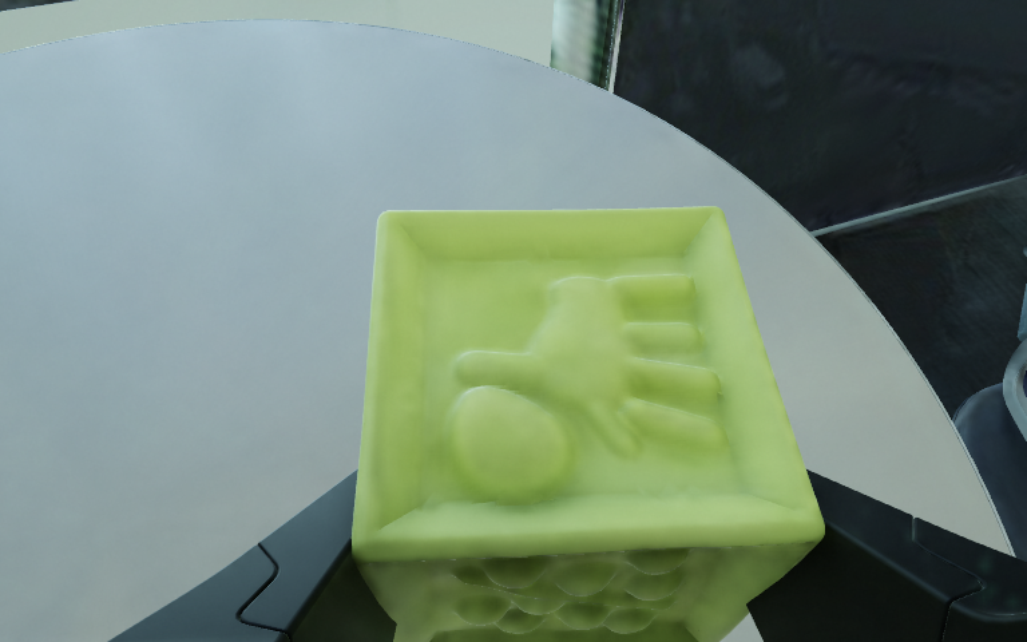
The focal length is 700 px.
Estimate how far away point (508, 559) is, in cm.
8.8
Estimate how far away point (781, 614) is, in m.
0.090
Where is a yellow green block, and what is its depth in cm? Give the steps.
Position in the image: (657, 430)
Opposite edges: (362, 423), (790, 423)
Apparent span = 790 - 362 = 428 px
Physical span ≈ 5.2 cm
Distance = focal length * physical span / apparent span = 700 * 5.2 / 428 = 8.5 cm
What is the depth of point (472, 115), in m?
0.551
